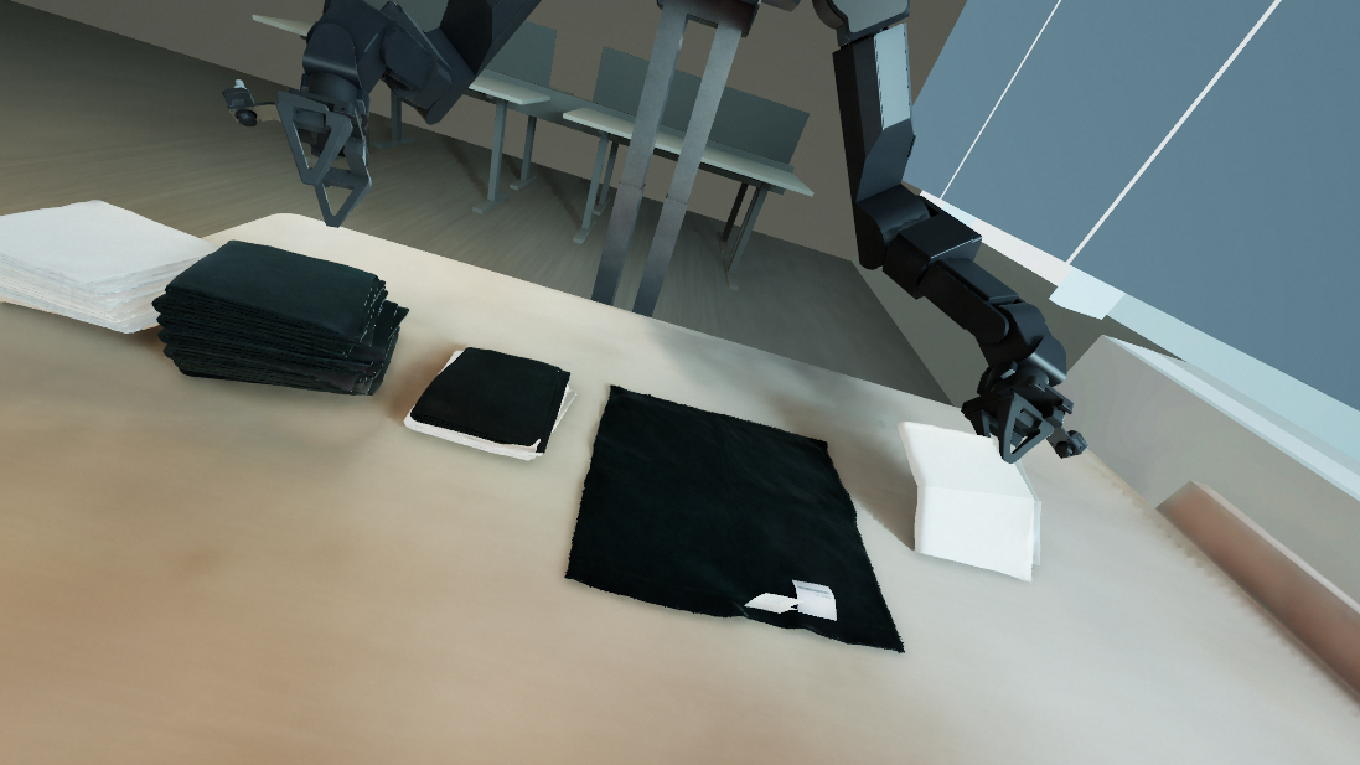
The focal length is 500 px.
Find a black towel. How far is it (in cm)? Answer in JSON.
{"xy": [732, 500], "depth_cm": 54.1}
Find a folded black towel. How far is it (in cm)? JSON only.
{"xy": [324, 296], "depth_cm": 49.7}
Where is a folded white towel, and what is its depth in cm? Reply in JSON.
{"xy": [957, 474], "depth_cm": 57.0}
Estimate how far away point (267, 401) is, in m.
0.486
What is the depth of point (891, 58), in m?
0.700
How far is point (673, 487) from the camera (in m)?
0.532
